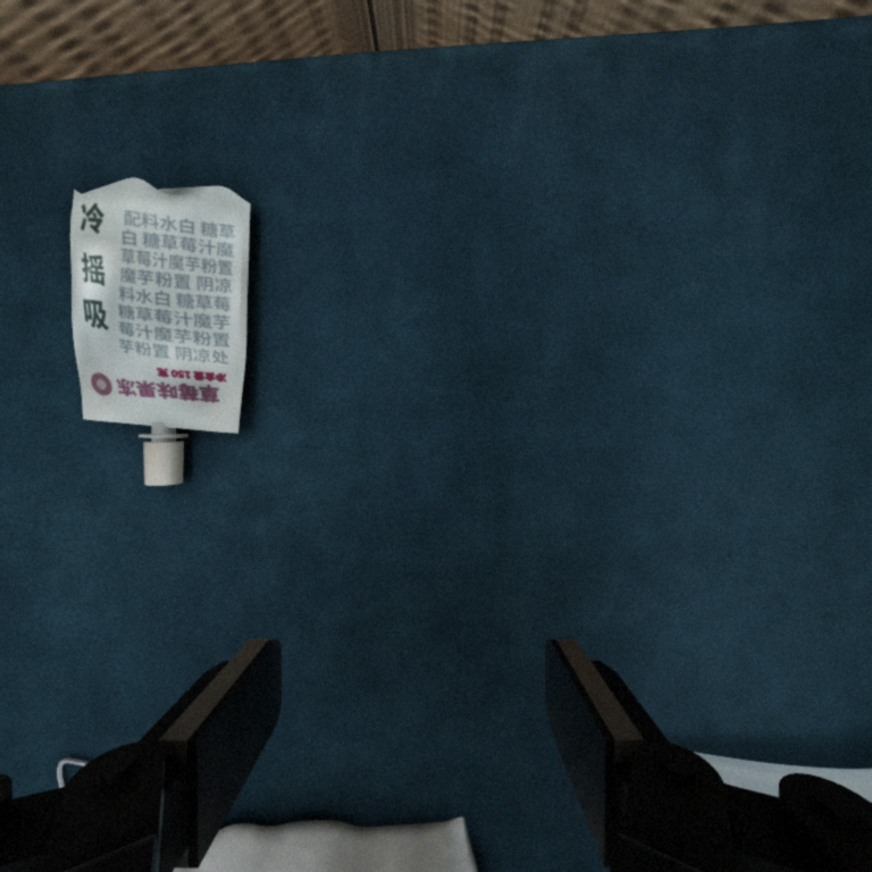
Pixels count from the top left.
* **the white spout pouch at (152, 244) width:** 8.1 cm
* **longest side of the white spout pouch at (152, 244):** 11.4 cm
